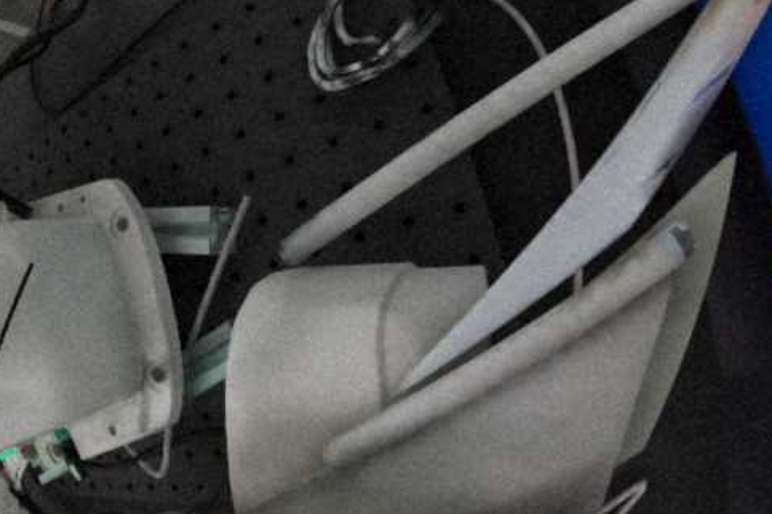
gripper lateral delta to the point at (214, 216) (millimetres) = 63 left
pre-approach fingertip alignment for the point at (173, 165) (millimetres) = 100 left, 169 up
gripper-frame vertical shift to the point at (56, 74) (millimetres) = 280 up
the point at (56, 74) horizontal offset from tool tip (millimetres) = 241 left
